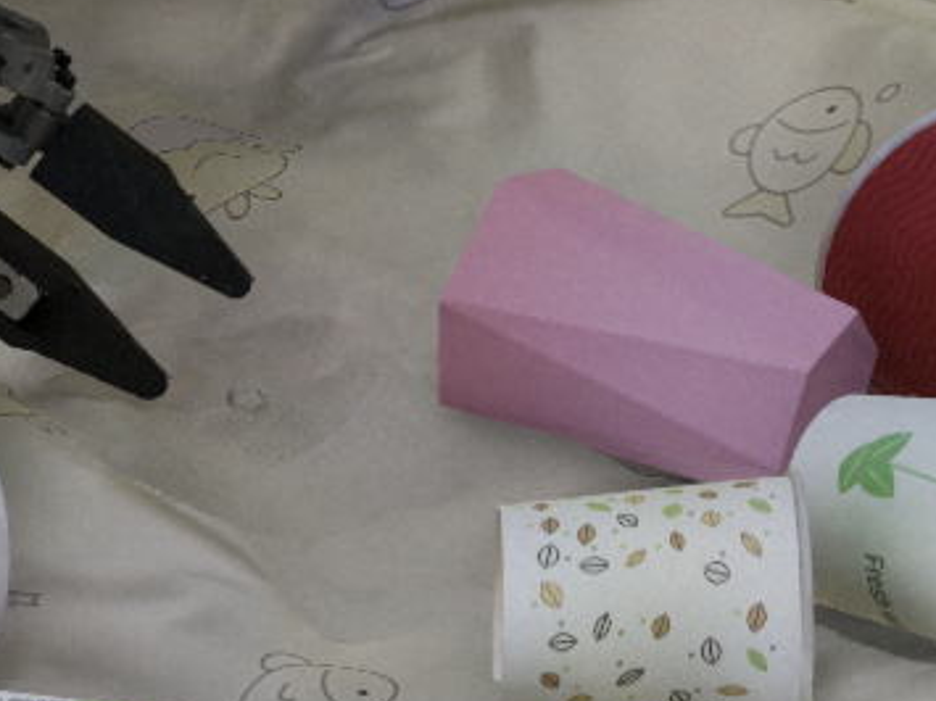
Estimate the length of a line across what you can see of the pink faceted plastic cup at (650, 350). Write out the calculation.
Real size ≈ 6.0 cm
Edge pixels: (602, 450), (705, 237)
Size in the image = √((705 - 602)² + (450 - 237)²) = 237 px
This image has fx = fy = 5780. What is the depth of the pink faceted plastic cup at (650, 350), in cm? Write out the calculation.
Distance from the camera = focal length × real size / size in the image = 5780 × 6.0 / 237 = 146.3 cm
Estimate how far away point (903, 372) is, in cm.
149.5
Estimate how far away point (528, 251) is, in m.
1.486
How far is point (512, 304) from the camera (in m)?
1.483
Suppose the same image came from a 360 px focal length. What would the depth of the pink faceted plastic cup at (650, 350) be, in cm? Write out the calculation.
Distance from the camera = focal length × real size / size in the image = 360 × 6.0 / 237 = 9.1 cm
